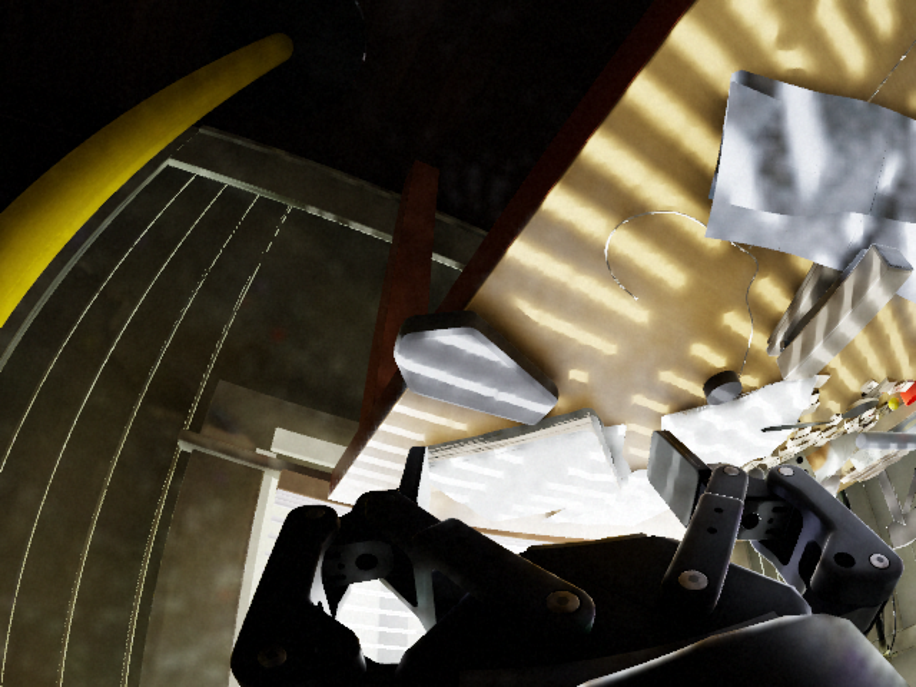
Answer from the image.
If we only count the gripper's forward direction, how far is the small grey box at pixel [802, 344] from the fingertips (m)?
About 0.055 m, forward only.

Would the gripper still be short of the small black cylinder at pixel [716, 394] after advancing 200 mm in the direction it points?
no

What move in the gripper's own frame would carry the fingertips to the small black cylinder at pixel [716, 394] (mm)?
You'd move 162 mm right, 20 mm down and 117 mm forward.

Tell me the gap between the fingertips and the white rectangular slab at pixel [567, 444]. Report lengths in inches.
Distance is 6.5 in.

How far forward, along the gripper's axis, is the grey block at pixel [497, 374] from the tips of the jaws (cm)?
About 9.1 cm.

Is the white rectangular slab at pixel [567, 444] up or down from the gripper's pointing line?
Shift down.

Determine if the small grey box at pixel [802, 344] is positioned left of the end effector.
no

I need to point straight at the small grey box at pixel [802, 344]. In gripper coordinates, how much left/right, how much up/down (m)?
Aligning the claw with the small grey box at pixel [802, 344] in the tool frame takes 0.186 m right and 0.031 m up.

